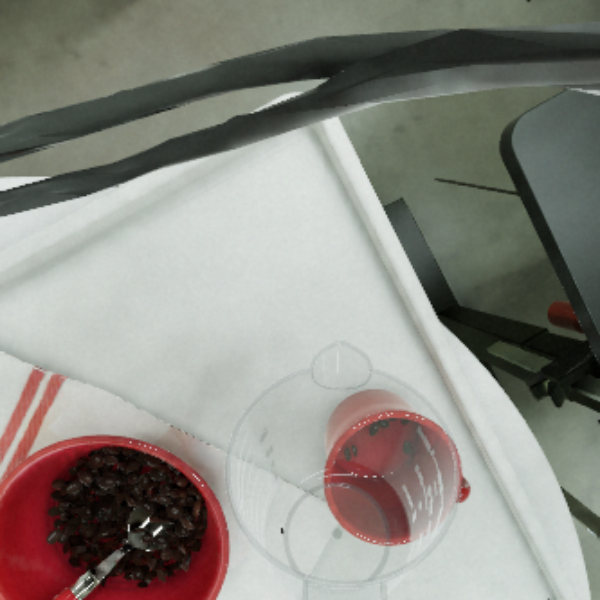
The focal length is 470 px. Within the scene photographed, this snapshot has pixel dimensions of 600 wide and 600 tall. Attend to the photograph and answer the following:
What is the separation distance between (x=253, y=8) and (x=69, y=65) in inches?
16.19

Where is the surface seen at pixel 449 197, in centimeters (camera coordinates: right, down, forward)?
(35.4, -23.6, 108.8)

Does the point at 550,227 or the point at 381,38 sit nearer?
the point at 381,38

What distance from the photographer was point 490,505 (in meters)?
0.385

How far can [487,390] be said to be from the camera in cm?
38.3

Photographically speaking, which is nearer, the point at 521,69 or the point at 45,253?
the point at 521,69

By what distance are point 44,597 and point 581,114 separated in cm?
49.9

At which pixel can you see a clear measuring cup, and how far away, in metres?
(327,521), 0.225 metres

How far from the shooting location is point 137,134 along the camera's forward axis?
3.497ft

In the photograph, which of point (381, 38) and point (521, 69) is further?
point (381, 38)

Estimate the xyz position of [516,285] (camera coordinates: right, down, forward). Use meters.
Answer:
(0.526, -0.032, 1.108)

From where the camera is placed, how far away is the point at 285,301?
0.368 m

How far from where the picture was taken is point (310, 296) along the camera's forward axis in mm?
368

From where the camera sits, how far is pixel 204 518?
1.184 feet

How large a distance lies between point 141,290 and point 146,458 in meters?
0.124

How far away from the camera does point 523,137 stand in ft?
1.000

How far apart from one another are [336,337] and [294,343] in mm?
33

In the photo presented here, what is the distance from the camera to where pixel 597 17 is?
106.1 centimetres
